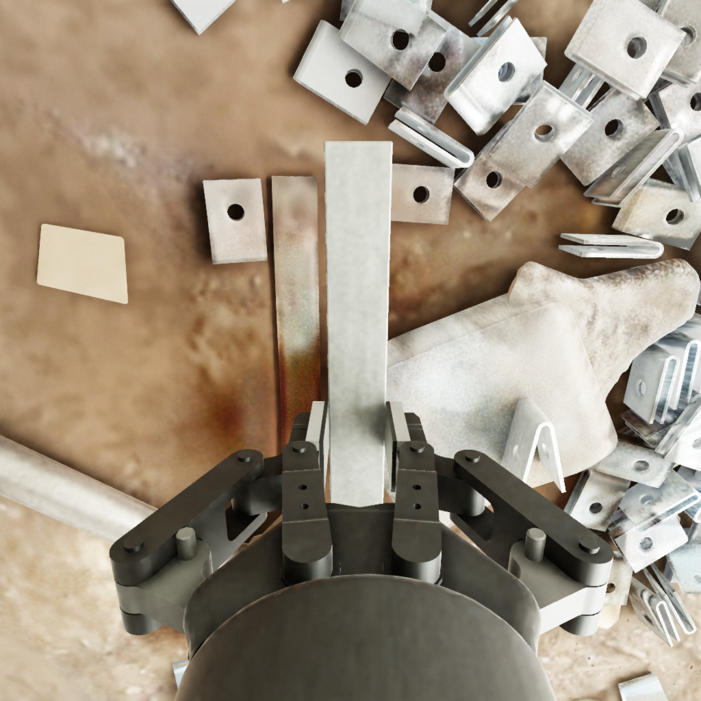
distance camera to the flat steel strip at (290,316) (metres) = 0.292
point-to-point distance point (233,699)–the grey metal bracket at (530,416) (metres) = 0.209
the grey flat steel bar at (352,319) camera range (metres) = 0.205
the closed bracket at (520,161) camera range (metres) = 0.254
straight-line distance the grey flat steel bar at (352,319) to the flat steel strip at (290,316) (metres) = 0.094
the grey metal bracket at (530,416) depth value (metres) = 0.254
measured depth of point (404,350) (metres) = 0.279
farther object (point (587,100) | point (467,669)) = point (587,100)
